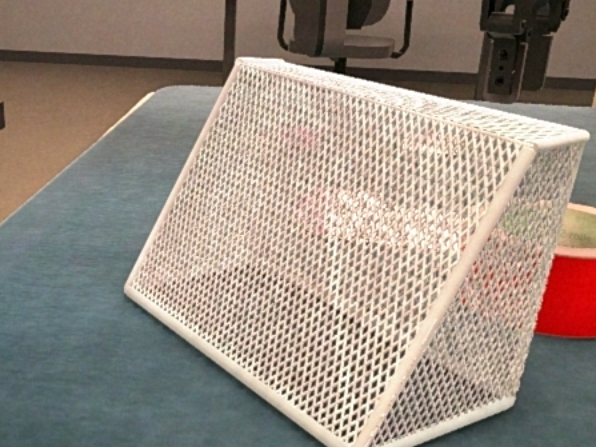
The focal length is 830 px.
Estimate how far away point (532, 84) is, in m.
0.580
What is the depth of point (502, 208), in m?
0.301
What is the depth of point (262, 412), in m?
0.356
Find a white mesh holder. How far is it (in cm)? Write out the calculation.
Pixel: (456, 115)
Edge pixels: (297, 423), (392, 87)
Apparent size = √((392 - 297)² + (423 - 87)²) = 349 px
Physical size ≈ 15.6 cm
Distance = focal length · physical size / apparent size = 830 · 15.6 / 349 = 37.1 cm
